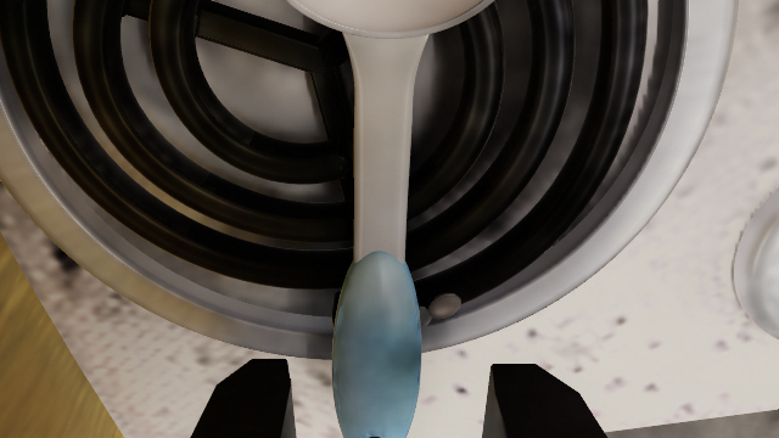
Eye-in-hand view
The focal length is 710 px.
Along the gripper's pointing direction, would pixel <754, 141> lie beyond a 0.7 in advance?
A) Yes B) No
A
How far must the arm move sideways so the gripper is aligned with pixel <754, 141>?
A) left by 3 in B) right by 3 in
B
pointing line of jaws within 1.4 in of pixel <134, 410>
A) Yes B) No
B
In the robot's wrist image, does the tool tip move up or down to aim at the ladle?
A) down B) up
B
